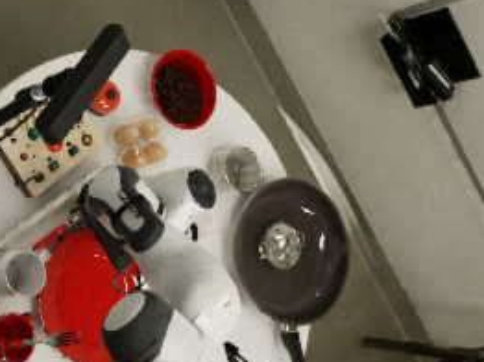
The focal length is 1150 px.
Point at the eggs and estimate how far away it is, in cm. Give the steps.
Location: (146, 143)
Opposite edges: (131, 117), (148, 169)
Apparent size = √((148 − 131)² + (169 − 117)²) = 55 px
True size ≈ 10.9 cm
Depth = focal length × true size / apparent size = 1150 × 10.9 / 55 = 227.9 cm
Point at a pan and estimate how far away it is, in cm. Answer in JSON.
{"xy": [296, 285], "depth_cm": 246.1}
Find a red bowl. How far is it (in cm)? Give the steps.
Location: (209, 95)
Opposite edges: (181, 49), (181, 129)
Apparent size = 129 − 49 = 80 px
True size ≈ 15.9 cm
Depth = focal length × true size / apparent size = 1150 × 15.9 / 80 = 228.6 cm
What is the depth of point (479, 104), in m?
2.958
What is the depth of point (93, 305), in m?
2.154
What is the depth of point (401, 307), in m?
3.626
